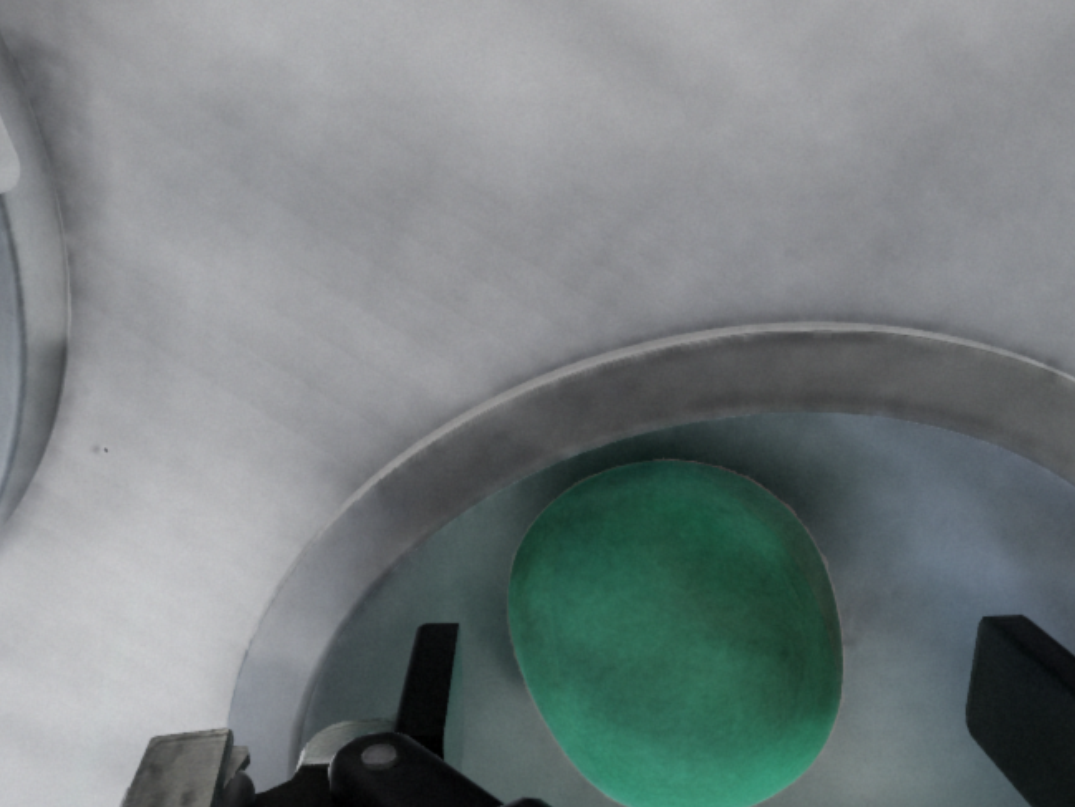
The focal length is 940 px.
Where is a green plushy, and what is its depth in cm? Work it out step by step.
Position in the image: (663, 622)
Endpoints: (520, 673), (837, 605)
Apparent size = √((837 - 520)² + (673 - 605)²) = 324 px
Actual size ≈ 5.6 cm
Depth = focal length · actual size / apparent size = 940 · 5.6 / 324 = 16.2 cm
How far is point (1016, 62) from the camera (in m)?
0.102
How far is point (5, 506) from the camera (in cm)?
11.9
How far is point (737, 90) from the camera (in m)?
0.103
